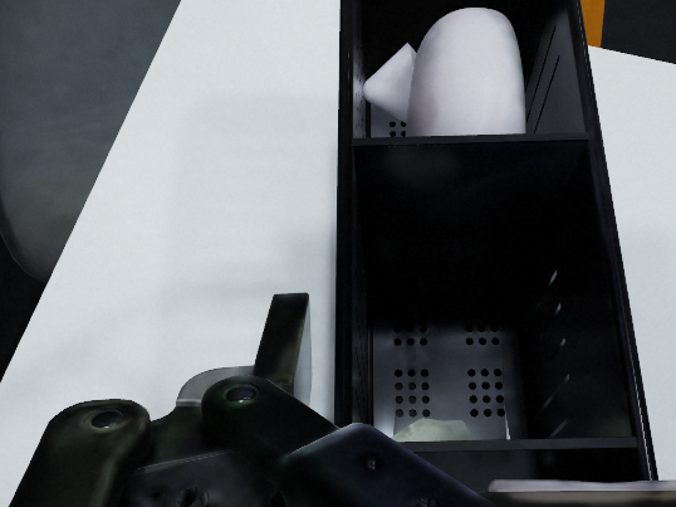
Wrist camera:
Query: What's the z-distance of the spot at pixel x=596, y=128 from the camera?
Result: 0.176 meters
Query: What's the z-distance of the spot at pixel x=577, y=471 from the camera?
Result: 0.169 meters
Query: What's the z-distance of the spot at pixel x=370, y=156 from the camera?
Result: 0.184 meters
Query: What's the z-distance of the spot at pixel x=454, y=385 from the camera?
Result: 0.249 meters
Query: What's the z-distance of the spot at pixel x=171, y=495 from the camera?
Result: 0.108 meters
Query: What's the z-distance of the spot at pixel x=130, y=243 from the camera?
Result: 0.294 meters
